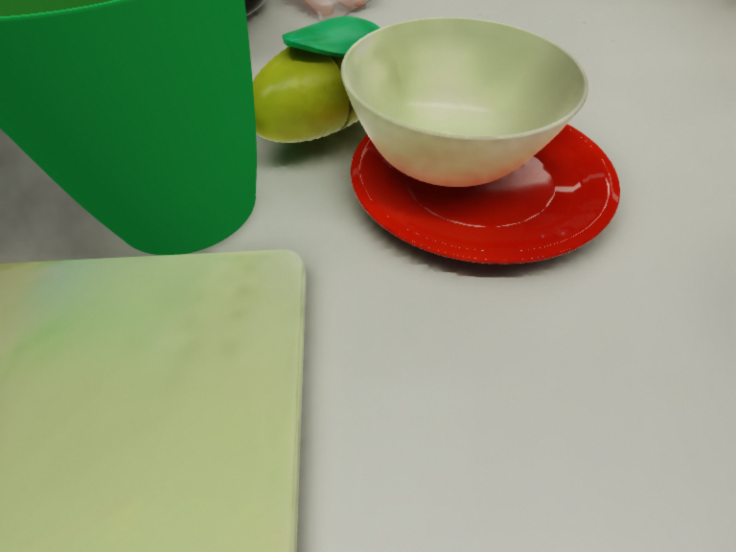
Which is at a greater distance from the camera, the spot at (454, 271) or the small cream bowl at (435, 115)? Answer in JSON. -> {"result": "small cream bowl at (435, 115)"}
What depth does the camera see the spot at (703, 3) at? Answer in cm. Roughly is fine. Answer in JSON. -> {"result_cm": 28}
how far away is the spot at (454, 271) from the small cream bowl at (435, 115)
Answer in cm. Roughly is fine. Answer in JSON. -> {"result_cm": 8}
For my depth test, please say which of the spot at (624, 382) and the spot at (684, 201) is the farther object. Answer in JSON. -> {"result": "spot at (684, 201)"}
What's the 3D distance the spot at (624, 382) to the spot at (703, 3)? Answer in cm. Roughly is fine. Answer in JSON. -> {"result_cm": 31}
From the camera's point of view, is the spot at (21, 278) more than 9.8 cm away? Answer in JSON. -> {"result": true}
